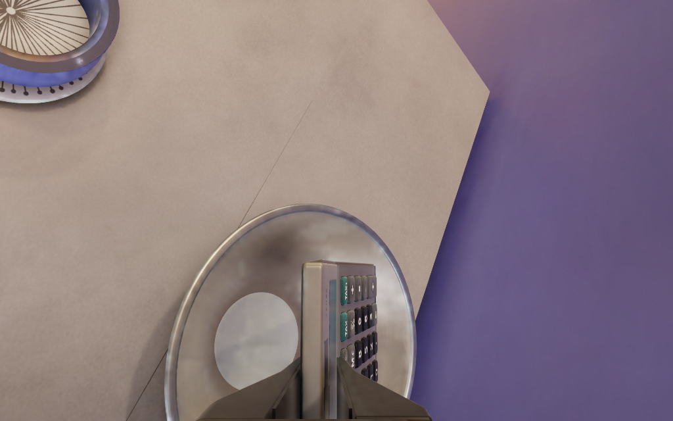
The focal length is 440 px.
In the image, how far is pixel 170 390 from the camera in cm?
22.0

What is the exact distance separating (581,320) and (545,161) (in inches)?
7.56

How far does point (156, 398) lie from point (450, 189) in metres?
0.384

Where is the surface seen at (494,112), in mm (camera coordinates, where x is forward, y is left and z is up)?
(599, -215, 134)

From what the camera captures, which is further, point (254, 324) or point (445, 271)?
point (445, 271)

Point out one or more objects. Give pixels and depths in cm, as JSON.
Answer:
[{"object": "blue tape roll", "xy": [68, 70], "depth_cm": 24.6}]

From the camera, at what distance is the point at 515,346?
15.41 inches

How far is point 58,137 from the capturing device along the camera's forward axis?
26.8cm

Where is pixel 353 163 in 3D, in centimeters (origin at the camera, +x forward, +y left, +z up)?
(43.0, -1.7, 4.6)

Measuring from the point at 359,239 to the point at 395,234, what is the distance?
0.133 meters

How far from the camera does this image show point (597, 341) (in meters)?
0.348

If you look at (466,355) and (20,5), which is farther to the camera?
(466,355)

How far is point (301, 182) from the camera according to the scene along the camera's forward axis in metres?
0.386

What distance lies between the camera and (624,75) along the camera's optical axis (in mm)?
480

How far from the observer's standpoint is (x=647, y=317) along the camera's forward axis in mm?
334

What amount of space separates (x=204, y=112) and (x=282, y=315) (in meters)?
0.170

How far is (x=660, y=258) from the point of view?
1.150 feet

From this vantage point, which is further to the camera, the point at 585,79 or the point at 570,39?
the point at 570,39
